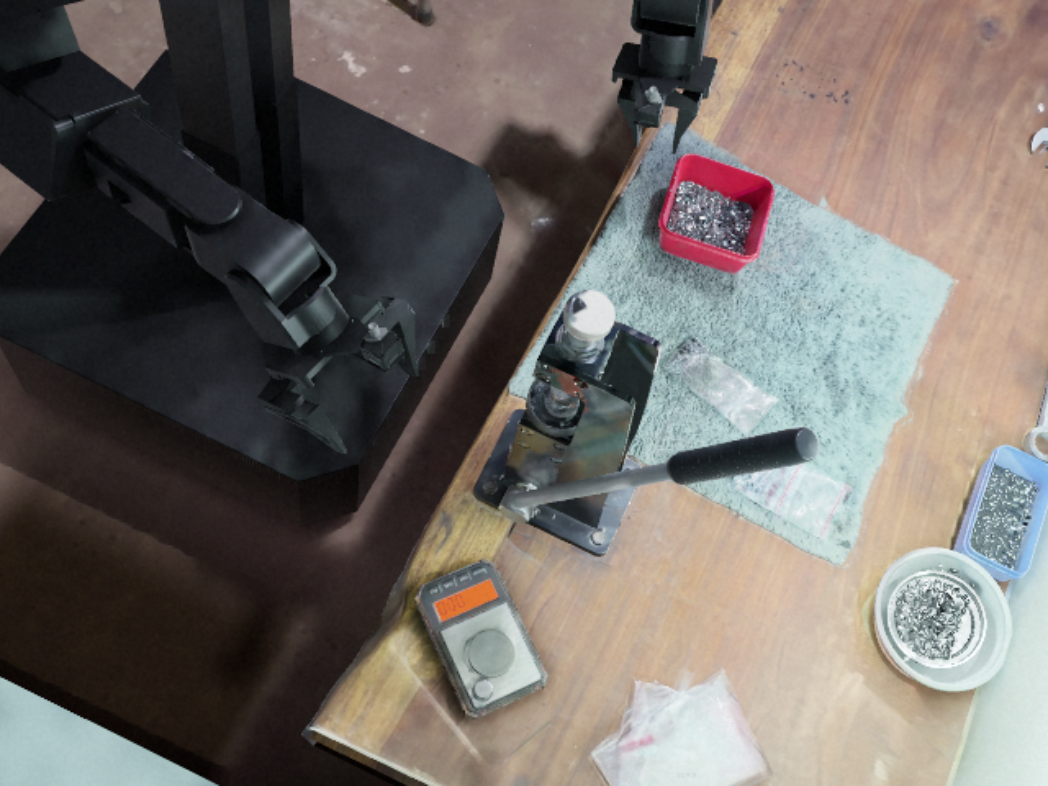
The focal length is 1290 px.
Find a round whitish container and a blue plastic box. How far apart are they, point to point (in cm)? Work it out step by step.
Round whitish container: pixel (952, 621), depth ≈ 132.1 cm
Blue plastic box: pixel (1017, 462), depth ≈ 141.3 cm
Difference in the image plane ≈ 18.5 cm
Depth difference = 141.3 − 132.1 = 9.2 cm
Distance = √(difference in the image plane² + depth difference²) = √(18.5² + 9.2²) = 20.7 cm
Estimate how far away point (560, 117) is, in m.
2.44
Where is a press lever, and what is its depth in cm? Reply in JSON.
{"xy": [803, 442], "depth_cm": 92.4}
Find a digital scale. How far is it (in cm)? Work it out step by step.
Location: (482, 621)
Edges: (449, 573), (509, 702)
Size in the image = √((509 − 449)² + (702 − 573)²) = 142 px
True size ≈ 13.7 cm
Depth = focal length × true size ÷ size in the image = 1290 × 13.7 ÷ 142 = 124.5 cm
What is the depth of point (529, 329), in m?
2.25
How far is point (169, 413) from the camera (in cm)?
181.7
